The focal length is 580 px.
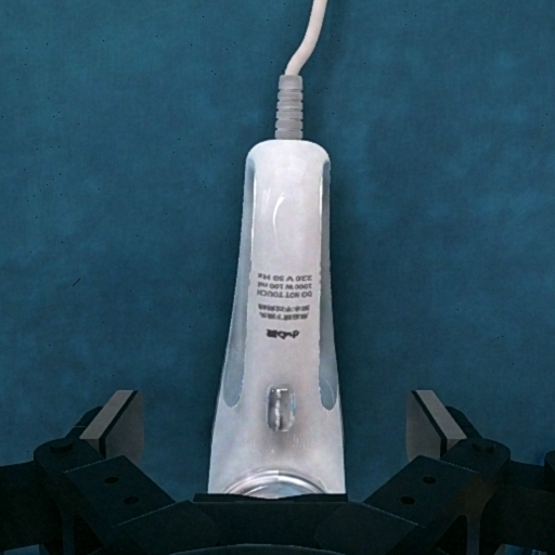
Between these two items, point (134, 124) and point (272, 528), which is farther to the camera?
point (134, 124)

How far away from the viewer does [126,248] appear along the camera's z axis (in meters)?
0.316

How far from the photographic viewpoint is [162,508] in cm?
9.7

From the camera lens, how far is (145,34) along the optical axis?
0.299 metres

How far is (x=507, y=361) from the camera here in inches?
12.78

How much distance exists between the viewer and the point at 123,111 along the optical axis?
30.5cm

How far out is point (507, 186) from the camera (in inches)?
12.19

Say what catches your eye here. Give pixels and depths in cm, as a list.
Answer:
- white steamer cord (310, 35): 26.0 cm

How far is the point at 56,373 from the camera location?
12.89 inches

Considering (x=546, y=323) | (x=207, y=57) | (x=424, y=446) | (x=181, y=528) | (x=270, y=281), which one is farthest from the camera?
(x=546, y=323)

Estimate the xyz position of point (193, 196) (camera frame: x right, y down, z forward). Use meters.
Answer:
(-0.045, -0.044, 0.312)

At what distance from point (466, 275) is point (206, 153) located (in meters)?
0.157

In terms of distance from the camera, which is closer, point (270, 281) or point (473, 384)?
point (270, 281)

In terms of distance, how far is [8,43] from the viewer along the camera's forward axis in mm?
300

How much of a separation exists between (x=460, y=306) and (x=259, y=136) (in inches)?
5.68

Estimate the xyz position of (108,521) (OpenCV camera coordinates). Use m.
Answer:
(-0.028, 0.040, 0.097)

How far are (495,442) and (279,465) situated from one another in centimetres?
11.8

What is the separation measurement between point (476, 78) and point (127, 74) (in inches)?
7.24
